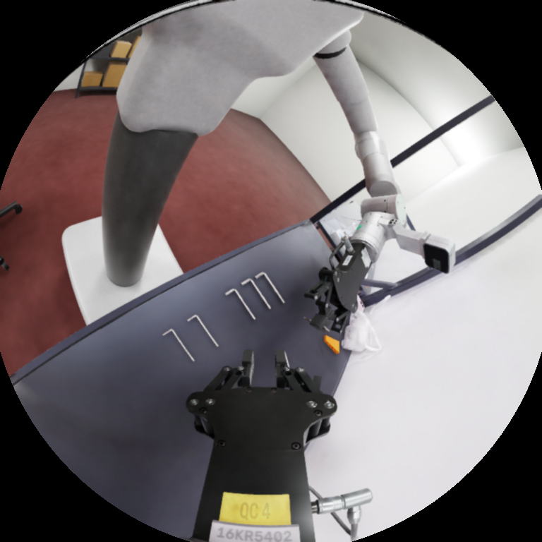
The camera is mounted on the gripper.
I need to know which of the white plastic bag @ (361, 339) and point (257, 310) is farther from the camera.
white plastic bag @ (361, 339)
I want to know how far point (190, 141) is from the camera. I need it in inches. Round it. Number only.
10
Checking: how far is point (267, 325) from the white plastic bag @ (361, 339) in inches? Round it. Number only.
11
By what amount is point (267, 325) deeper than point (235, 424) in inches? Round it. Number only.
11
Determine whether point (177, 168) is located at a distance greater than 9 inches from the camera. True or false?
True.
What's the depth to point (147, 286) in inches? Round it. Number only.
26
